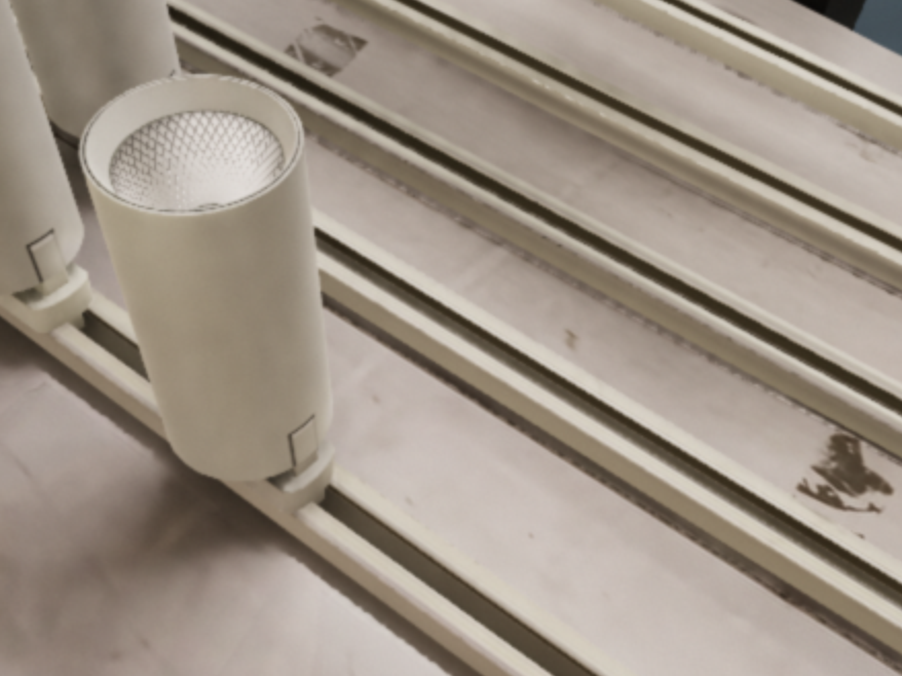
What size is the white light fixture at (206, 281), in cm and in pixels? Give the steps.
Actual size ~ 17.4 cm
Endpoints: (184, 76), (229, 480)
Size in the image = sqrt((229 - 184)**2 + (480 - 76)**2) = 406 px
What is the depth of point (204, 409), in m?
0.439
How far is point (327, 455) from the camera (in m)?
0.505
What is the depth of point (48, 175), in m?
0.502
